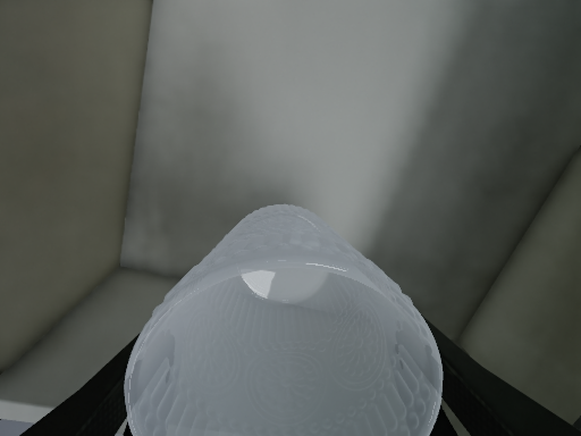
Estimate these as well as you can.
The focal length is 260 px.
**Find the distance between the surface at <362, 13> and the camera.**
177 millimetres

**Say the depth of the surface at <9, 227>.**
110 millimetres

**Which has the larger distance to the camera, the surface at <139, 233> or the surface at <370, 47>?**
the surface at <139, 233>

**Find the distance between the surface at <493, 332> and the camera.**
244 millimetres

**Which is closer to where the photo was taken from, the surface at <44, 397> or the surface at <422, 130>?**
the surface at <44, 397>

**How far do you reckon the surface at <362, 13> is from the surface at <9, 227>?**
227 millimetres

